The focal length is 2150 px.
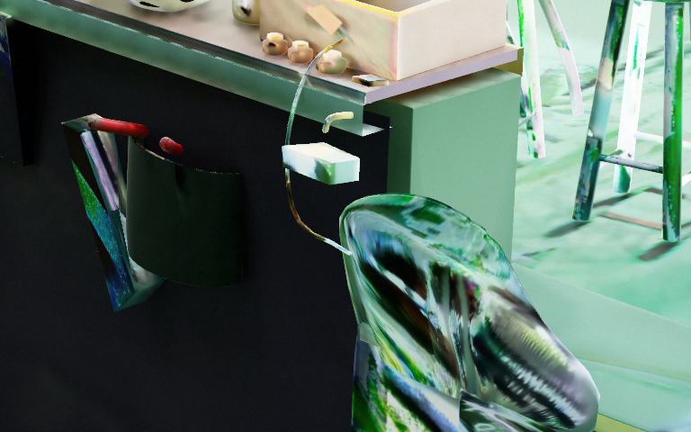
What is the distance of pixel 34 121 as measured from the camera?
10.310 ft

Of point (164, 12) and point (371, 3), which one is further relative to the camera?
point (164, 12)

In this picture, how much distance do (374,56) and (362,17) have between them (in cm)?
5.0

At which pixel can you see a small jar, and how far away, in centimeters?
(279, 47), 271.5 centimeters

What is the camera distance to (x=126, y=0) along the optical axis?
9.694 feet

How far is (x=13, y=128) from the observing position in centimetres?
313.4

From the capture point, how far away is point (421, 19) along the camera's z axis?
103.76 inches

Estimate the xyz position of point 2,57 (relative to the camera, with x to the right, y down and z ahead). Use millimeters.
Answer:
(-493, -228, 3089)

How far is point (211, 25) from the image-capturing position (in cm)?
284.6

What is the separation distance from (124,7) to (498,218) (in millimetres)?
583

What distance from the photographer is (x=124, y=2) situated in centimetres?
294.6

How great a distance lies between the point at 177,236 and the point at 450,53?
0.447 m

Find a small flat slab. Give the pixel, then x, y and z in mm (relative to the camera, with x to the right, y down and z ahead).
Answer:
(366, 79), at (26, -166, 2612)

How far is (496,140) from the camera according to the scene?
109.92 inches

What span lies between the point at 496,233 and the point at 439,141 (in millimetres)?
197

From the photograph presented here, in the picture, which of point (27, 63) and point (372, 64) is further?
point (27, 63)

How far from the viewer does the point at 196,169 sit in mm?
2804

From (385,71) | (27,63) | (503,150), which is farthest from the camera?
(27,63)

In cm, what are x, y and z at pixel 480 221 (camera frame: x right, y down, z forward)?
(17.6, 0.8, 281.3)
